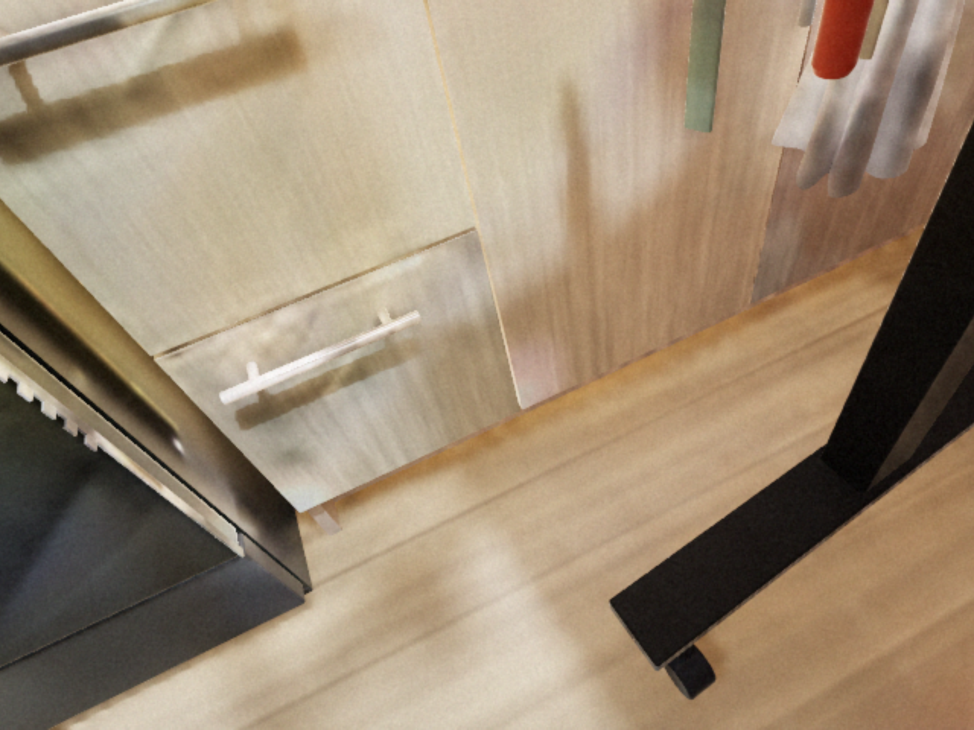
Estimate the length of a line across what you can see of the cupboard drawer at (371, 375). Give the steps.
True span ~ 30.0 cm
Opposite edges: (225, 434), (500, 324)
Span in the image = sqrt((500 - 225)**2 + (434 - 324)**2) = 296 px
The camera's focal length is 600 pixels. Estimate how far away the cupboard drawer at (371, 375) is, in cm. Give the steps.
Distance = focal length * true span / span in the image = 600 * 30.0 / 296 = 60.8 cm
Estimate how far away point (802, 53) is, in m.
0.58
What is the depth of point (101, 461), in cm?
44.1
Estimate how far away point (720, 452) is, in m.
0.83
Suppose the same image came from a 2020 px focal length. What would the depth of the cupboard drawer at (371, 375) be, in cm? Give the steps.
Distance = focal length * true span / span in the image = 2020 * 30.0 / 296 = 204.7 cm
